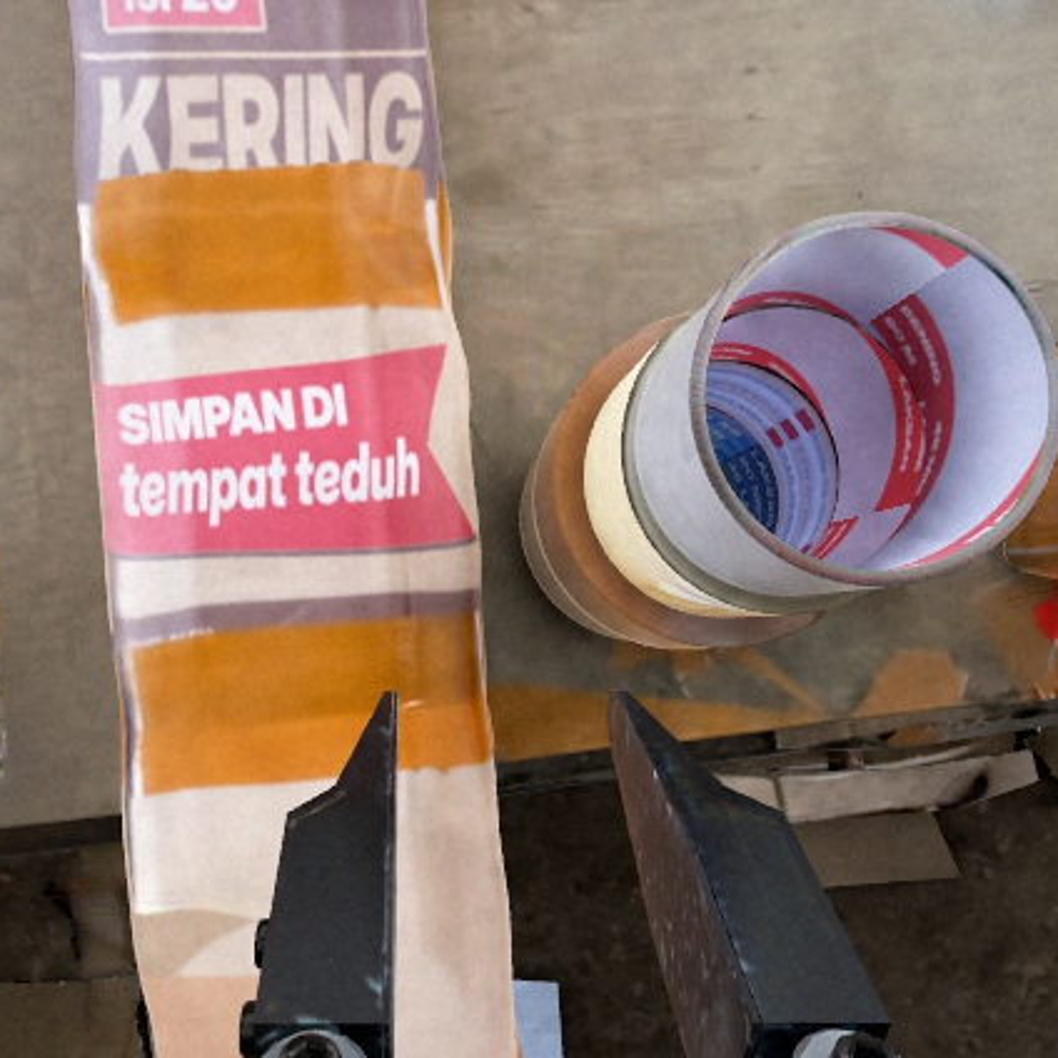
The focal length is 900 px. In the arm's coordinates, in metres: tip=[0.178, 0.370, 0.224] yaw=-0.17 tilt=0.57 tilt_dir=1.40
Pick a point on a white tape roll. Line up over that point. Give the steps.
White tape roll: pixel (954, 338)
Going straight down, the gripper lands at: (455, 672)
Offset right in the image ~ 0.118 m
Offset up in the image ~ 0.082 m
Image right, in the arm's axes = (cos(yaw), sin(yaw)) = (cos(-0.17), sin(-0.17)) = (0.986, -0.169)
Image up, in the arm's axes = (-sin(yaw), cos(yaw)) = (0.169, 0.986)
Move = offset right * image right + offset up * image up = 0.118 * (0.986, -0.169) + 0.082 * (0.169, 0.986) = (0.130, 0.061) m
Target = tip + move = (0.178, 0.370) + (0.130, 0.061) = (0.308, 0.431) m
Length of the move = sqrt(0.130**2 + 0.061**2) = 0.144 m
Lined up before moving (within 0.02 m)? 0.144 >= 0.02, so no
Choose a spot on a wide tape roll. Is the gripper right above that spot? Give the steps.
Wide tape roll: pixel (862, 520)
Going straight down, the gripper lands at: (455, 672)
Offset right in the image ~ 0.119 m
Offset up in the image ~ 0.045 m
Image right, in the arm's axes = (cos(yaw), sin(yaw)) = (cos(-0.17), sin(-0.17)) = (0.986, -0.169)
Image up, in the arm's axes = (-sin(yaw), cos(yaw)) = (0.169, 0.986)
Move = offset right * image right + offset up * image up = 0.119 * (0.986, -0.169) + 0.045 * (0.169, 0.986) = (0.125, 0.024) m
Target = tip + move = (0.178, 0.370) + (0.125, 0.024) = (0.303, 0.394) m
Length of the move = sqrt(0.125**2 + 0.024**2) = 0.127 m
Lined up (within 0.02 m)? 0.127 >= 0.02, so no
